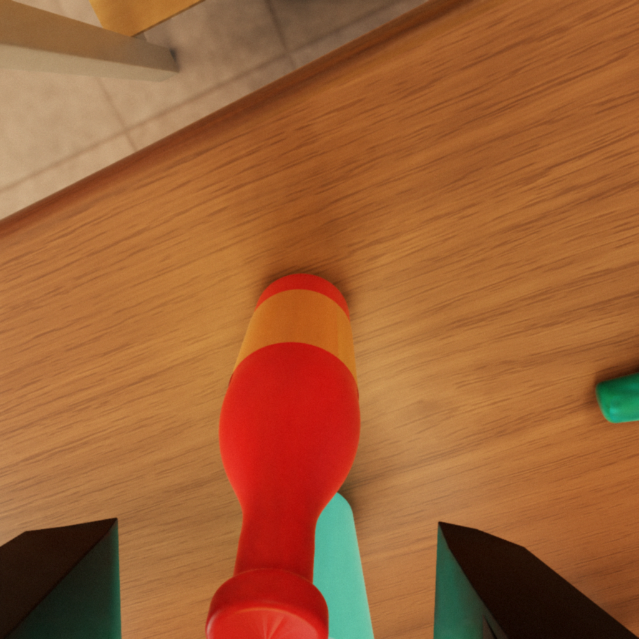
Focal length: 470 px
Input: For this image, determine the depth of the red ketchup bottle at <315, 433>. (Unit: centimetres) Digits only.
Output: 9.0
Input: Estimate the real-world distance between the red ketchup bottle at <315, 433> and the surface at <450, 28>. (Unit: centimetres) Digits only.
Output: 11.1
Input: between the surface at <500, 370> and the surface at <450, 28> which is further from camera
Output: surface at <500, 370>
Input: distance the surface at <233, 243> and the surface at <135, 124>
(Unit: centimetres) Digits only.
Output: 75.8
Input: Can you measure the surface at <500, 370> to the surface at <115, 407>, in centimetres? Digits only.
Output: 14.4
